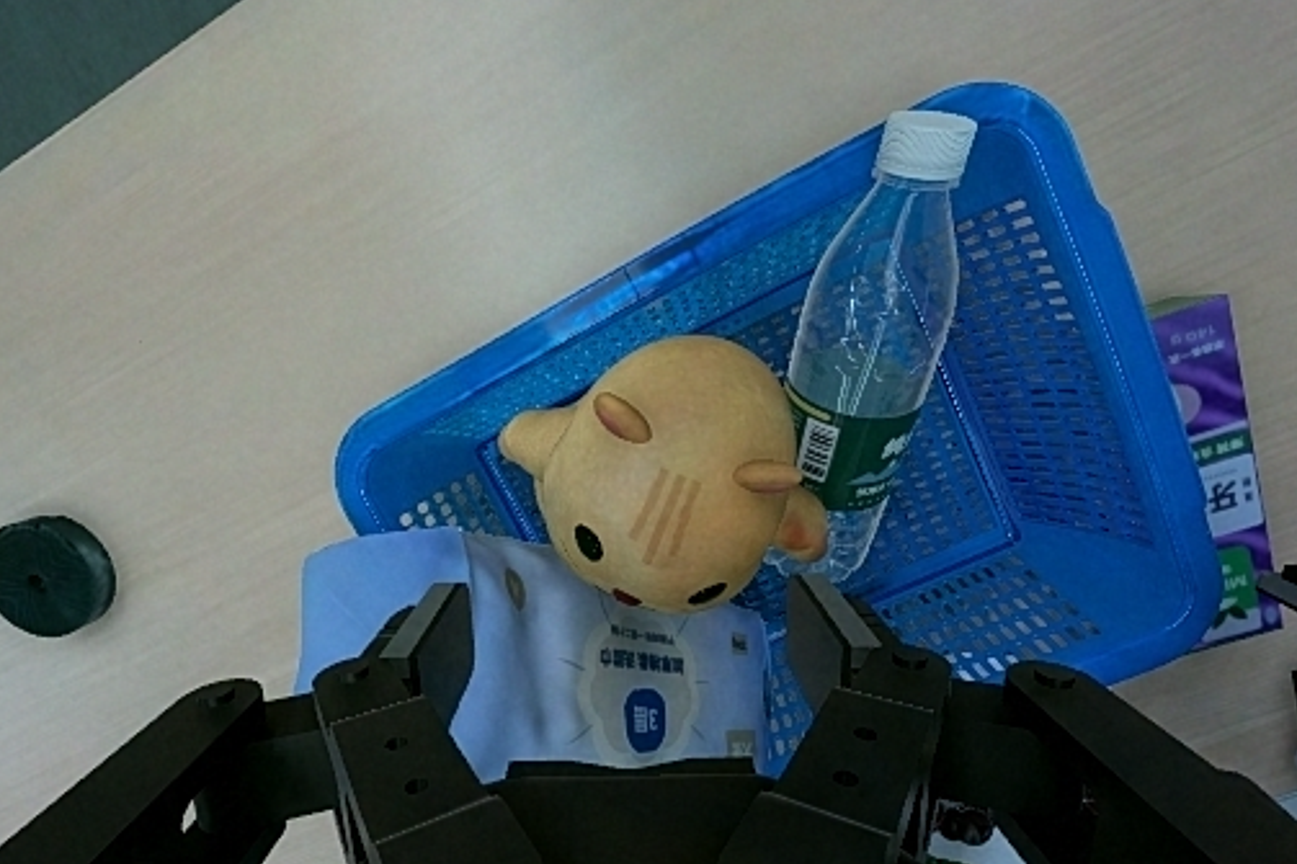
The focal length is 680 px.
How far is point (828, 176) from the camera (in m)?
0.278
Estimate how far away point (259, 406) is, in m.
0.434
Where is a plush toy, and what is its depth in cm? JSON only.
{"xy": [689, 514], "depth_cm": 21.5}
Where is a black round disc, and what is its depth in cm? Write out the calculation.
Position in the image: (58, 589)
Edge pixels: (28, 518), (67, 633)
Size in the image = √((67 − 28)² + (633 − 518)²) = 121 px
Real size ≈ 8.2 cm
Depth = focal length × real size ÷ size in the image = 680 × 8.2 ÷ 121 = 46.1 cm
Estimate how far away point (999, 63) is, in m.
0.352
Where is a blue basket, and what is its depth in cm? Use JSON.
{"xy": [1030, 163], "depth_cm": 27.2}
